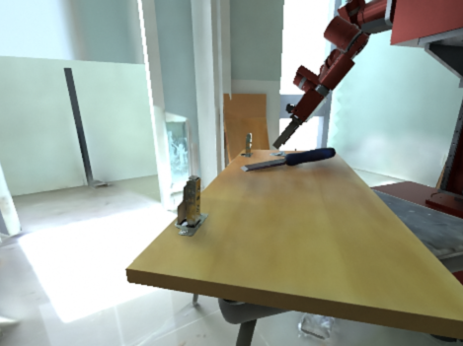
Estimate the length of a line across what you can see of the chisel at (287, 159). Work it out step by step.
Physical size: about 24.5 cm
Endpoints: (241, 169), (335, 150)
Apparent size = sqrt((335 - 241)^2 + (169 - 150)^2) = 96 px
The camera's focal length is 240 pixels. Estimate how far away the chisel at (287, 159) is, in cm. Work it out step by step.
Distance from the camera = focal length * physical size / apparent size = 240 * 24.5 / 96 = 61.2 cm
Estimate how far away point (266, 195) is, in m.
0.403
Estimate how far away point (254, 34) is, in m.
1.254
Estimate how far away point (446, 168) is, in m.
0.812
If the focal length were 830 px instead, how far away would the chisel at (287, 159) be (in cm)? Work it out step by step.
Distance from the camera = focal length * physical size / apparent size = 830 * 24.5 / 96 = 211.8 cm
